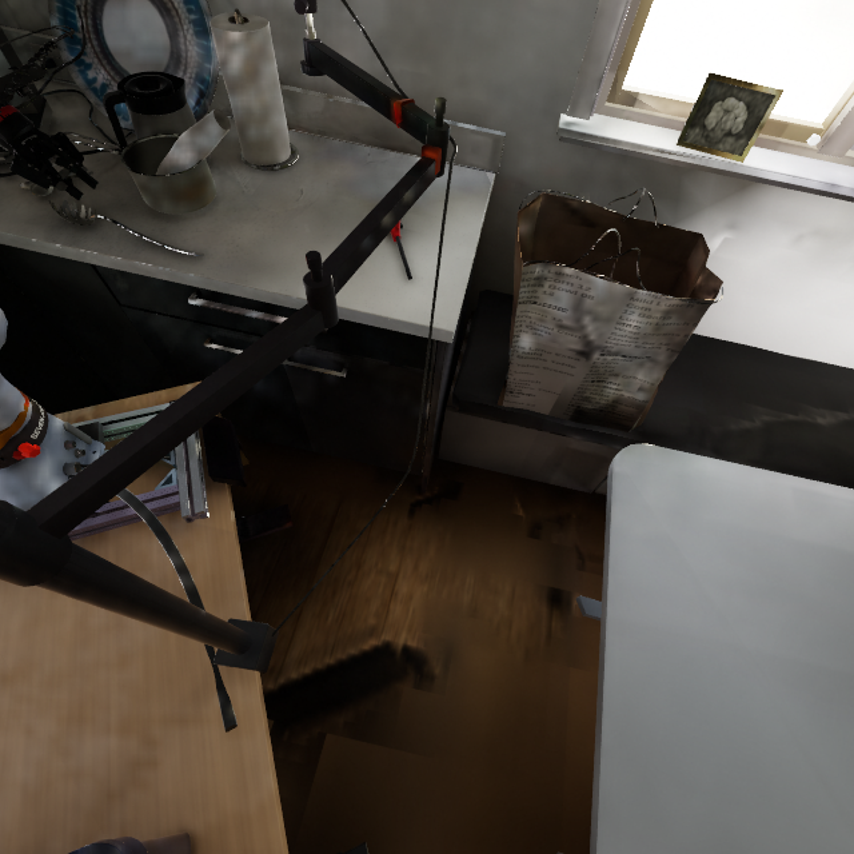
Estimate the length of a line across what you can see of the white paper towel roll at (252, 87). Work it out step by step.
True span ≈ 12.0 cm
Endpoints: (228, 93), (278, 81)
Span in pixels = √((278 − 228)² + (93 − 81)²) = 51 px
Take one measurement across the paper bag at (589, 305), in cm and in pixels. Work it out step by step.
True span ≈ 41.6 cm
Endpoints: (513, 297), (703, 317)
Span in pixels = √((703 − 513)² + (317 − 297)²) = 191 px
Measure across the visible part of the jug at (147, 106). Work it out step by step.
True span ≈ 15.3 cm
Endpoints: (140, 72), (154, 134)
Span in pixels = √((154 − 140)² + (134 − 72)²) = 64 px
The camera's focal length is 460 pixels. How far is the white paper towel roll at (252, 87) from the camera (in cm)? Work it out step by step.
Distance from the camera = focal length × true span / span in pixels = 460 × 12.0 / 51 = 108.2 cm
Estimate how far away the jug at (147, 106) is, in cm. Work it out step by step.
Distance from the camera = focal length × true span / span in pixels = 460 × 15.3 / 64 = 110.0 cm
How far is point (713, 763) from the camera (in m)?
0.75
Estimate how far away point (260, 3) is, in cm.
110.0
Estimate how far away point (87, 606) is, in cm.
77.9
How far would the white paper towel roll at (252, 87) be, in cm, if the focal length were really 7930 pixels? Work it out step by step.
Distance from the camera = focal length × true span / span in pixels = 7930 × 12.0 / 51 = 1865.9 cm
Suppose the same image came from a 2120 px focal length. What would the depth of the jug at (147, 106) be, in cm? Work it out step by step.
Distance from the camera = focal length × true span / span in pixels = 2120 × 15.3 / 64 = 506.8 cm
